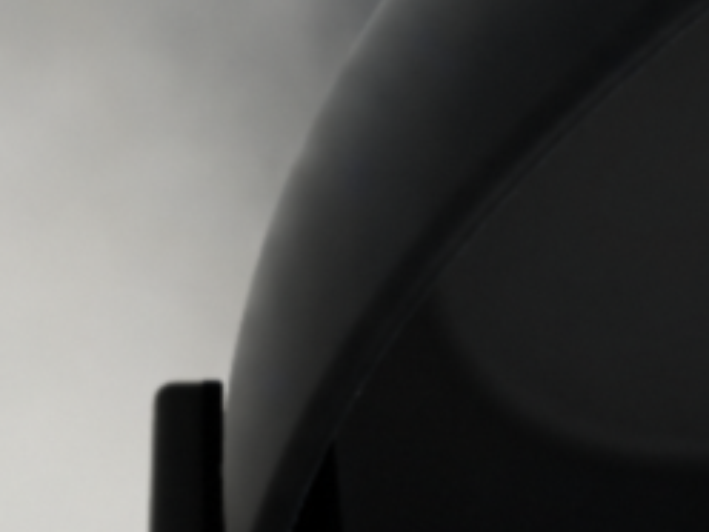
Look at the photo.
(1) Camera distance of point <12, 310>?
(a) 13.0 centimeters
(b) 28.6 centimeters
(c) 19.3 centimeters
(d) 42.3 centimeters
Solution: (c)
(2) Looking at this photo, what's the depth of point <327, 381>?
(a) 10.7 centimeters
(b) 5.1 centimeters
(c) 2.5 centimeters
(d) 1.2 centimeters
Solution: (a)
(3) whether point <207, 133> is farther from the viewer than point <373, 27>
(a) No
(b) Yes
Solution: (b)
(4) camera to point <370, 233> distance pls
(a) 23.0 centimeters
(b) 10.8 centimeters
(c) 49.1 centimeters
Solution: (b)
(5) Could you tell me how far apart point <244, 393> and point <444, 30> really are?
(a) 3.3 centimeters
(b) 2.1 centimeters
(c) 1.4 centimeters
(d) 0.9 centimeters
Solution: (a)
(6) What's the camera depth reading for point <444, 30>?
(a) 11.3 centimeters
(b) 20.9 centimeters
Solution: (a)
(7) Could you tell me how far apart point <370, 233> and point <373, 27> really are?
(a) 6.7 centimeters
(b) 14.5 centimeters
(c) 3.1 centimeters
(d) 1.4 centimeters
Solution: (c)
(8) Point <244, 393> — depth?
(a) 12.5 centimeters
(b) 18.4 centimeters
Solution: (a)
